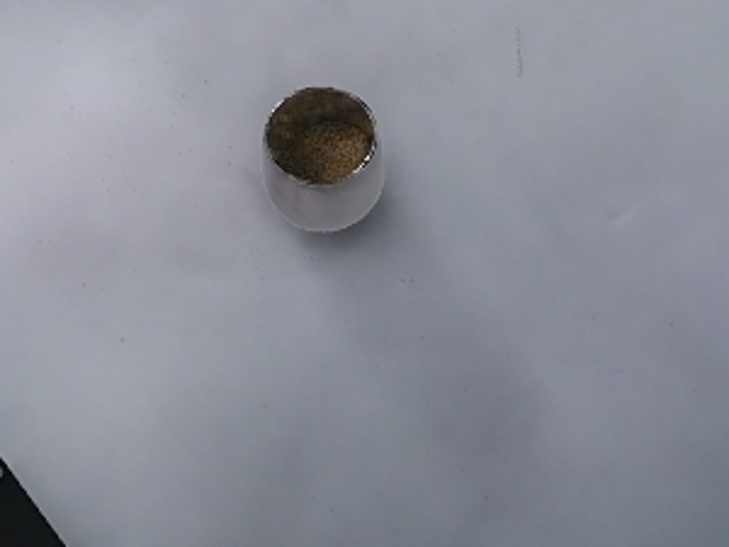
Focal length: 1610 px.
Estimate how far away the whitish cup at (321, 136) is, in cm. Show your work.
Real span: about 8.8 cm
Opposite edges: (321, 85), (321, 230)
Span in the image = 230 - 85 = 145 px
Depth = focal length * real span / span in the image = 1610 * 8.8 / 145 = 97.7 cm
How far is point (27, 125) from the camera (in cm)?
105.5
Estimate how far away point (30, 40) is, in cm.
108.7
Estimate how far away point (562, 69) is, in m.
1.054
